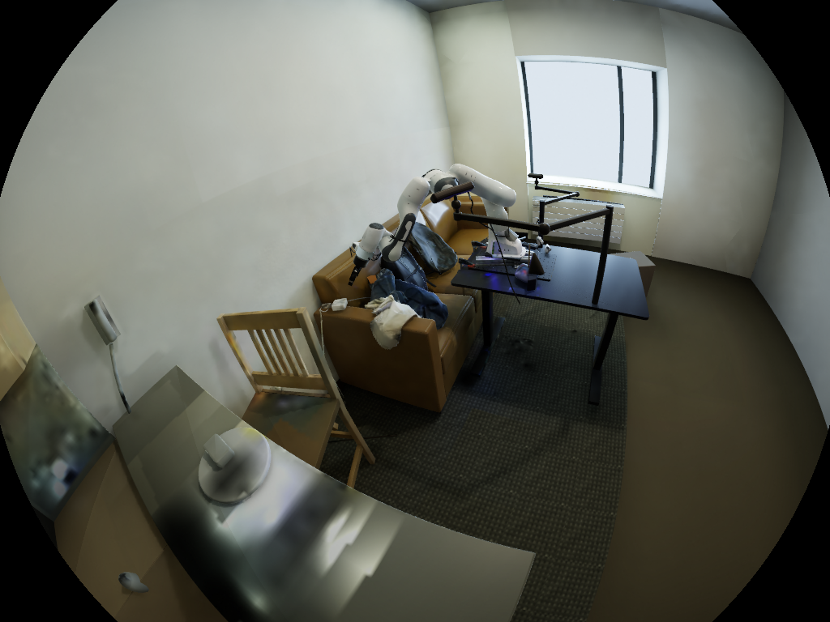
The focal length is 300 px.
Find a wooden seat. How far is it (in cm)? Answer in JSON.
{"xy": [288, 414], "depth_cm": 111.0}
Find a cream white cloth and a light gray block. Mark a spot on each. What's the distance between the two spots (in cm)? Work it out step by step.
Cream white cloth: pixel (390, 338), depth ≈ 135.4 cm
Light gray block: pixel (216, 450), depth ≈ 54.5 cm
Difference in the image plane ≈ 42.2 cm
Depth difference = 135.4 - 54.5 = 80.9 cm
Straight-line distance = sqrt(difference in the image plane^2 + depth difference^2) = sqrt(42.2^2 + 80.9^2) = 91.2 cm
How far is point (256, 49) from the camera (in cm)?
89.2
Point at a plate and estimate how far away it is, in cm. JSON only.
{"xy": [241, 442], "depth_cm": 59.5}
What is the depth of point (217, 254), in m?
1.063
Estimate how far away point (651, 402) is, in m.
1.407
